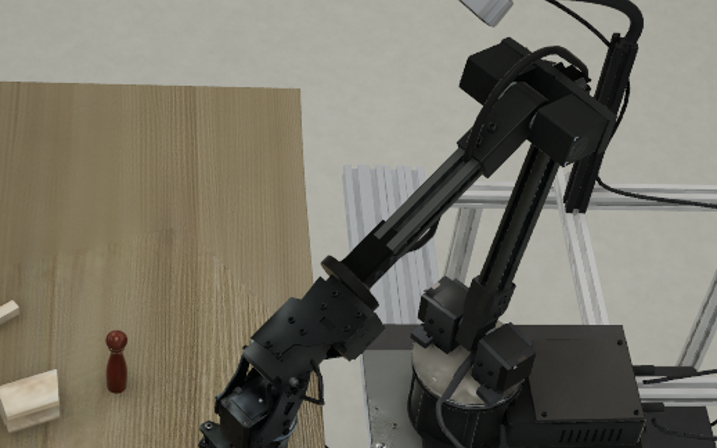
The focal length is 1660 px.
I want to know how far the dark red wooden pin near x=114, y=385 is from the camera. Answer in meters. Just the number.
1.41
Tell me the distance from the viewpoint to the wooden block near x=32, y=392. Answer in meters. Just the number.
1.37
the depth at the spot at pixel x=323, y=354 (meters)? Just the number.
1.13
Quick one: depth of the spot at pixel x=165, y=181 (meters)? Just the number.
1.58
Roughly how far is the spot at pixel x=169, y=264 from the spot at pixel x=302, y=390 in the actual scene (meters)? Just the number.
0.42
Quick one: depth of the spot at pixel x=302, y=390 (meters)? Just the number.
1.13
i need the depth for the spot at pixel x=128, y=245
Answer in meters. Just the number.
1.53
